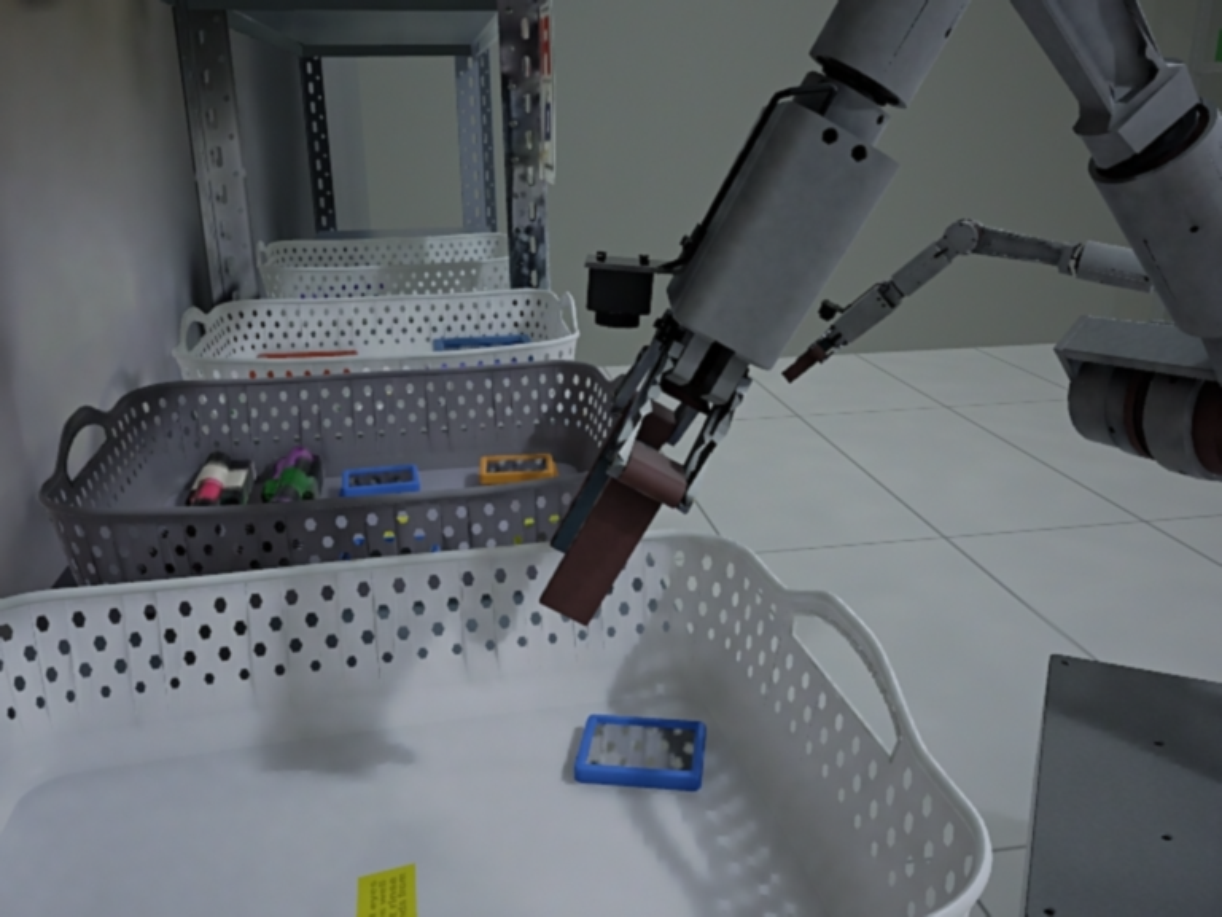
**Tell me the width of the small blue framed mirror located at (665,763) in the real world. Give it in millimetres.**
Around 53mm.

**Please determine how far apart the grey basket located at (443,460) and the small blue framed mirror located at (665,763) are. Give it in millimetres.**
Around 416mm.

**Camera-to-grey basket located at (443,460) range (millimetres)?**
Around 805mm.

